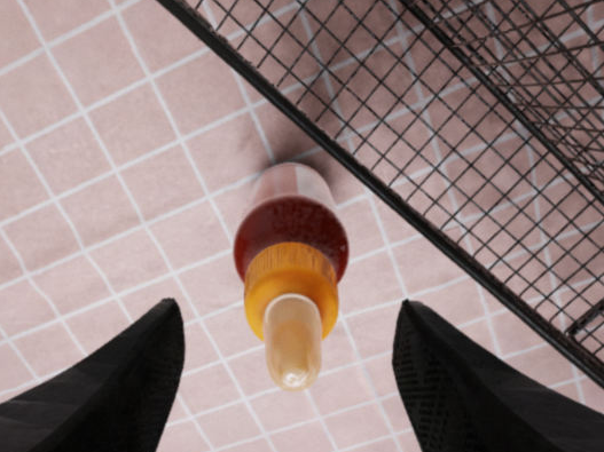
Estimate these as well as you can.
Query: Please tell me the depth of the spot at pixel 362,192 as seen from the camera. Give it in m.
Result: Close to 0.257 m.
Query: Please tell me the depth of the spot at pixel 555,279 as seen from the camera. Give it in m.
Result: Close to 0.282 m.
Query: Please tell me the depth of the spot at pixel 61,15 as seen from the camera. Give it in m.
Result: Close to 0.218 m.
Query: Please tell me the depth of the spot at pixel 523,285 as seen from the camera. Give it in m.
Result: Close to 0.282 m.
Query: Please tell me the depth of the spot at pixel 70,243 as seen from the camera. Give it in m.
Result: Close to 0.260 m.
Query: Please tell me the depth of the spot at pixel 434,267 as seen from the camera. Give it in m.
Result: Close to 0.271 m.
